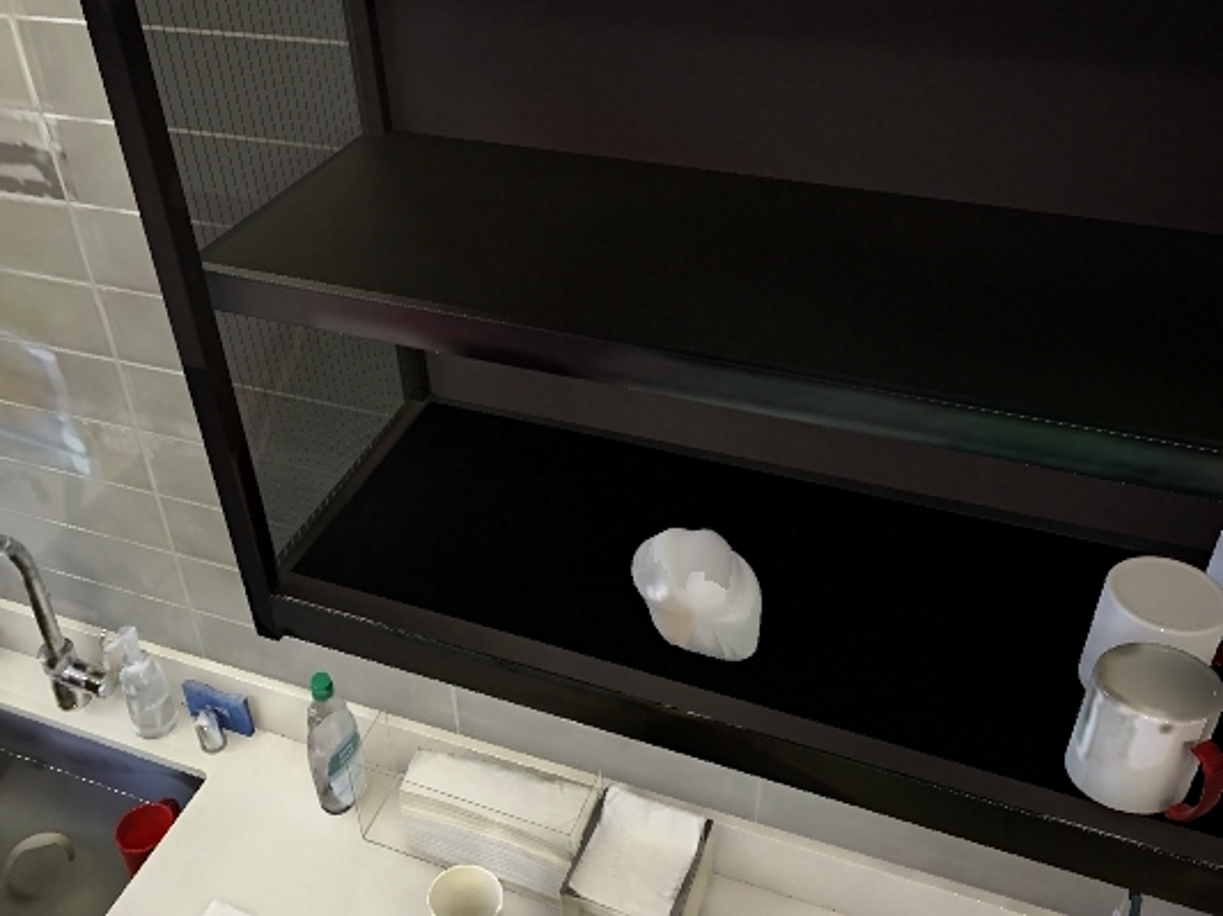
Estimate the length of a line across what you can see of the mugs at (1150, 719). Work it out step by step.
Physical span ≈ 11.8 cm
Edges: (1137, 814), (1161, 645)
Span in the image = √((1161 − 1137)² + (814 − 645)²) = 171 px
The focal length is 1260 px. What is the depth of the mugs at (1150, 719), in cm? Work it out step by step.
Depth = focal length × physical span / span in the image = 1260 × 11.8 / 171 = 86.9 cm
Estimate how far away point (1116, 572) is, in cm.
92.8
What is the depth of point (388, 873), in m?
1.639
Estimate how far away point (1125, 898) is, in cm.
135.7
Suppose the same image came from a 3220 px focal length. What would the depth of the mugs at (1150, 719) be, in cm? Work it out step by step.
Depth = focal length × physical span / span in the image = 3220 × 11.8 / 171 = 222.2 cm
